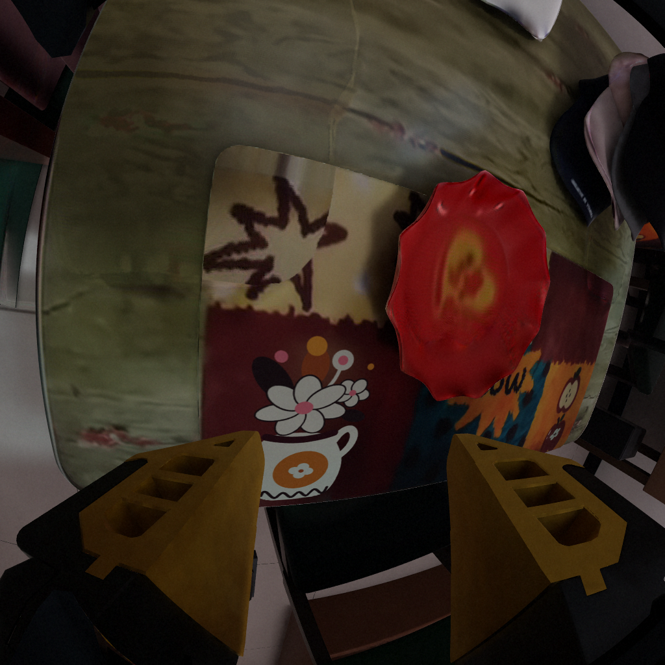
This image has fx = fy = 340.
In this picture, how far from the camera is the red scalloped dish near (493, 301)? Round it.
31 centimetres
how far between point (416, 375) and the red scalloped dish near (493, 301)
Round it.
13 centimetres
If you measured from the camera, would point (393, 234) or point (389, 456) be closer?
point (393, 234)
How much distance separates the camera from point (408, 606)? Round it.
111 centimetres
